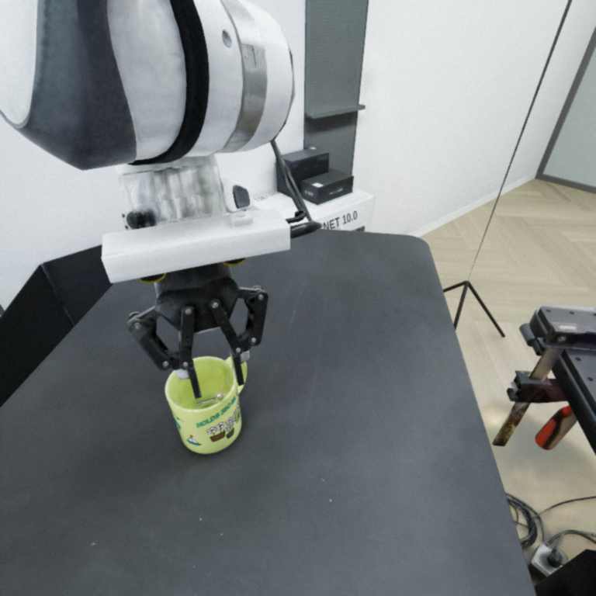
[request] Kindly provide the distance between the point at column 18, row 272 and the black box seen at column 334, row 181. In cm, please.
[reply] 108.8
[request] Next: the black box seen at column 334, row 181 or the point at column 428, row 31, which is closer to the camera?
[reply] black box seen at column 334, row 181
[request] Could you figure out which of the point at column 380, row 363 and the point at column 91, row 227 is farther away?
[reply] point at column 91, row 227
